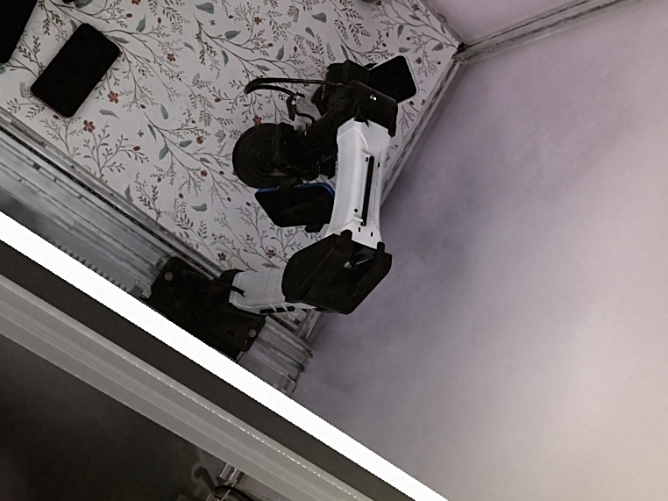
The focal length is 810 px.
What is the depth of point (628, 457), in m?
0.85
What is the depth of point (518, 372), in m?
1.06
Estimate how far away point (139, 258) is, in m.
1.32
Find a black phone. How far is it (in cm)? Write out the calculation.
Location: (84, 66)
Opposite edges: (47, 107), (103, 34)
Apparent span = sqrt((103 - 47)^2 + (107 - 34)^2) = 92 px
Physical span ≈ 14.8 cm
Distance = focal length * physical span / apparent span = 810 * 14.8 / 92 = 130.3 cm
